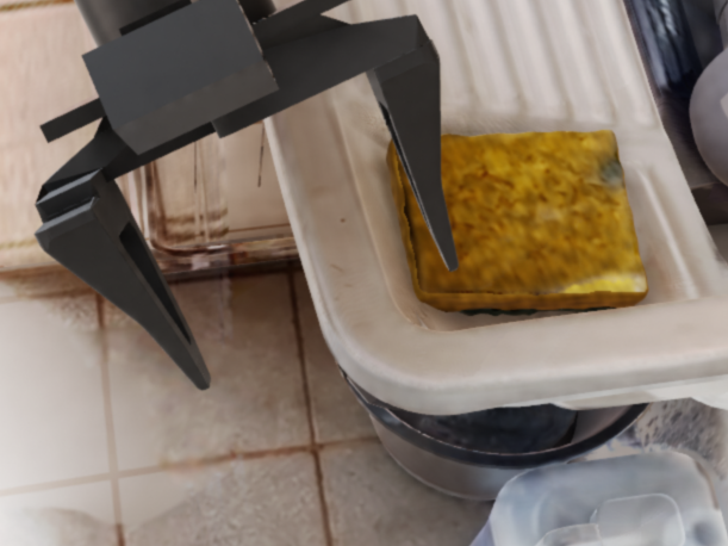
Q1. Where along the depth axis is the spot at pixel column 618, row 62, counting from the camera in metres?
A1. 0.669 metres

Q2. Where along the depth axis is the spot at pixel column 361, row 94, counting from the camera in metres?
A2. 0.590 metres

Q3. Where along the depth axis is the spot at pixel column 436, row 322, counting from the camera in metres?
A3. 0.574 metres

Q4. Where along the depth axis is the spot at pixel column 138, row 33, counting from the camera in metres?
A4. 0.368 metres

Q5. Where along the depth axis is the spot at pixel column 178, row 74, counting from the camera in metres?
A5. 0.365 metres

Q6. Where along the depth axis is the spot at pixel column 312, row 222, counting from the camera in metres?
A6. 0.555 metres

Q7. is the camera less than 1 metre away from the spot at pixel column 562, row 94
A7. yes

